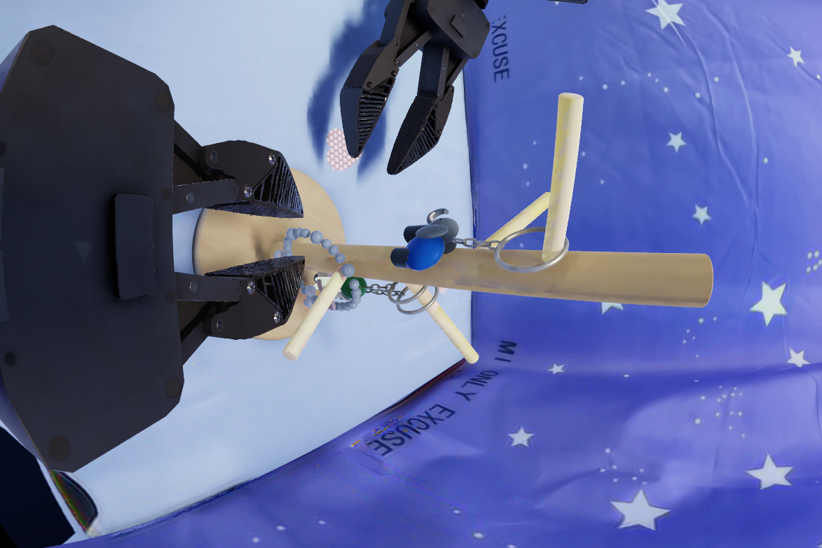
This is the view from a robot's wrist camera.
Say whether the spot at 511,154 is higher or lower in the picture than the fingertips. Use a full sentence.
In the picture, the spot at 511,154 appears higher than the fingertips.
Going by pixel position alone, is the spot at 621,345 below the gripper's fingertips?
Yes.
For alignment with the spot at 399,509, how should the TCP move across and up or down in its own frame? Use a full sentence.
The sideways and vertical offset from the gripper's axis to the spot at 399,509 is 2.1 in to the right and 8.0 in down.
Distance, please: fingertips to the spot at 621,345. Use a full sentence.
The spot at 621,345 is located 15.5 in from the end effector's fingertips.
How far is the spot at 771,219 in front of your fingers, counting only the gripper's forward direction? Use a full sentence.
The fingertips would draw level with the spot at 771,219 after a forward move of 3.6 in.
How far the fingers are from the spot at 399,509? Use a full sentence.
The spot at 399,509 sits 8.3 in from the gripper's fingertips.
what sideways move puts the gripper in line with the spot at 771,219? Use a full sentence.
Measured left/right from the fingertips, the spot at 771,219 sits 17.0 in to the right.
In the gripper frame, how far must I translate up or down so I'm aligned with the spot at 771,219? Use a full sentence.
On the wrist cam picture, the spot at 771,219 is away from where the fingers aim, vertically, by 0.7 in up.
